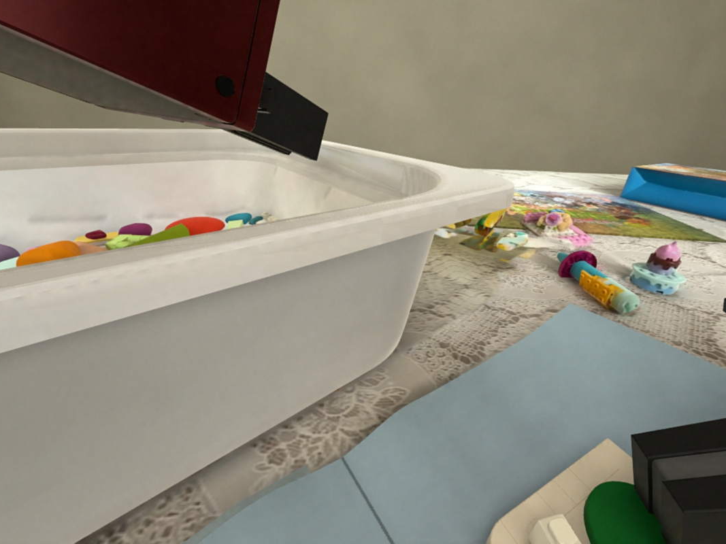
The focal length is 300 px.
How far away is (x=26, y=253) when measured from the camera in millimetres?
200

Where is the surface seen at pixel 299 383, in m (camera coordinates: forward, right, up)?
(0.118, -0.023, -0.042)

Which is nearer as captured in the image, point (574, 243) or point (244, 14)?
point (244, 14)

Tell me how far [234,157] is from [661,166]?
69.0 cm

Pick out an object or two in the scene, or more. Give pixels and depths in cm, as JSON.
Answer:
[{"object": "teal brick toy", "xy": [624, 299], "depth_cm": 19.6}, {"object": "cardboard box", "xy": [659, 181], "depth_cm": 46.2}]

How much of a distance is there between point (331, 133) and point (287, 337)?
2.113m

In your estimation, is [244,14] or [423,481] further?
[423,481]

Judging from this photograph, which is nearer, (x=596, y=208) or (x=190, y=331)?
(x=190, y=331)

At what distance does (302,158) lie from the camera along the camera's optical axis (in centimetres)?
26.7

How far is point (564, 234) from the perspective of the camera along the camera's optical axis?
311mm

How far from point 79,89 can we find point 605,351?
0.276 meters

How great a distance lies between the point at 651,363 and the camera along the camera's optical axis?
157mm

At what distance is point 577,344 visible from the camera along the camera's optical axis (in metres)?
0.171

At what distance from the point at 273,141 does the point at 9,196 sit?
23.4 cm

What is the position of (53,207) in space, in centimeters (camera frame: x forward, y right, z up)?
(26.2, -24.7, 5.2)

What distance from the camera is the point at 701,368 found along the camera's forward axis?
0.499 feet

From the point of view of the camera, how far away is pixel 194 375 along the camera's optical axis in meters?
0.086

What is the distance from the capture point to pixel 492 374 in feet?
0.489
